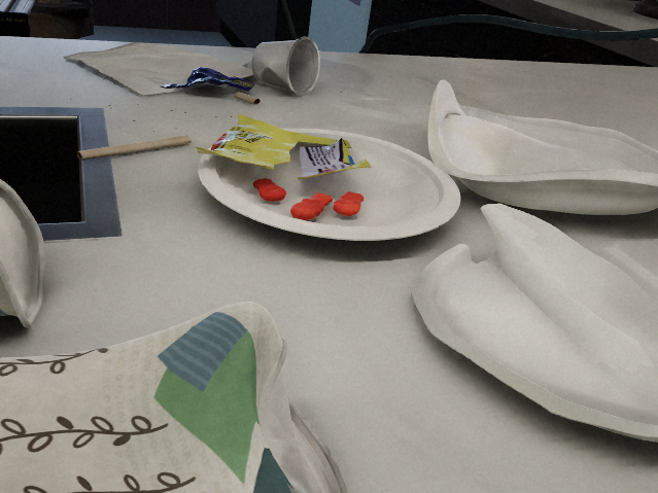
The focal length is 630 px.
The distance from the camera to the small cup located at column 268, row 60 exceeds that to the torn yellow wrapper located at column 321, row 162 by 14 cm.
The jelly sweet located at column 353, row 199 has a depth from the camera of 36 cm.
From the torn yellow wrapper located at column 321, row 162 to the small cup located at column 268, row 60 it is 18 cm.
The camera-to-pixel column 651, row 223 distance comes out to 41 cm.
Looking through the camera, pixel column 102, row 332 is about 24 cm away.
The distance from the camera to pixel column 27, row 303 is 25 cm.
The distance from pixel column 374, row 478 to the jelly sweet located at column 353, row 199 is 19 cm.
